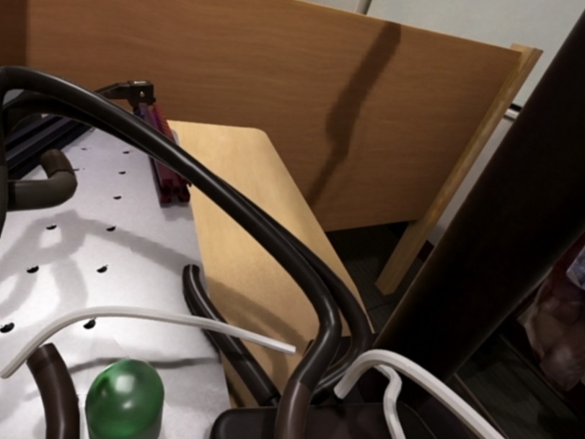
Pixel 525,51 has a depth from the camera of 37.0 inches.
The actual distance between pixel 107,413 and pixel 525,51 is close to 47.6 inches.
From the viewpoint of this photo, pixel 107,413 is 4.9 inches away.
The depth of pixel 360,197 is 40.4 inches.
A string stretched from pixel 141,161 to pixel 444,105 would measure 34.7 inches.
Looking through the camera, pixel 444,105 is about 36.8 inches away.
